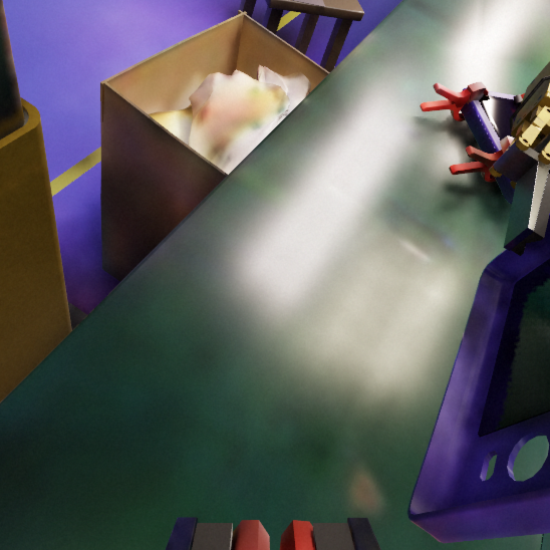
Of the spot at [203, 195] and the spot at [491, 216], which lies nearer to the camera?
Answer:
spot at [491, 216]
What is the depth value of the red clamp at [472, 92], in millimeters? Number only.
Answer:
643
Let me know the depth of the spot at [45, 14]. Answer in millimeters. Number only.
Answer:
1565
